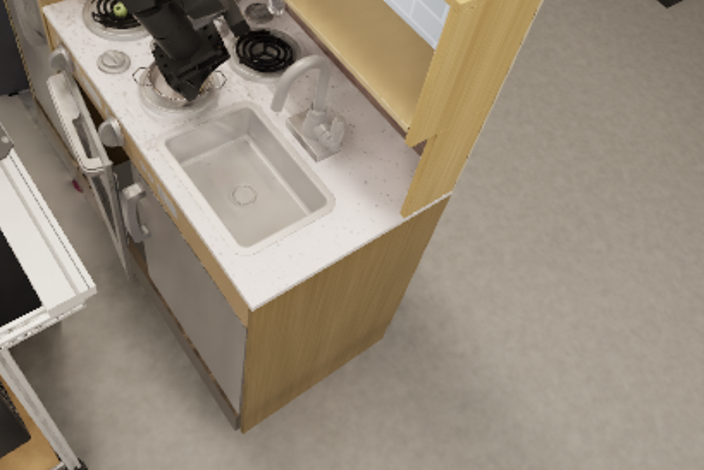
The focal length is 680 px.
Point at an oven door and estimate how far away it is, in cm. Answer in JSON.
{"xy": [97, 171], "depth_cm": 117.8}
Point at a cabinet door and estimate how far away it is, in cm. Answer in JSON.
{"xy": [226, 333], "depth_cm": 113.5}
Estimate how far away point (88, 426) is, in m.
1.378
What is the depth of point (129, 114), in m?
1.093
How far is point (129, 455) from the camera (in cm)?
136.1
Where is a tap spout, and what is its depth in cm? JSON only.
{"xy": [321, 104], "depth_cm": 105.9}
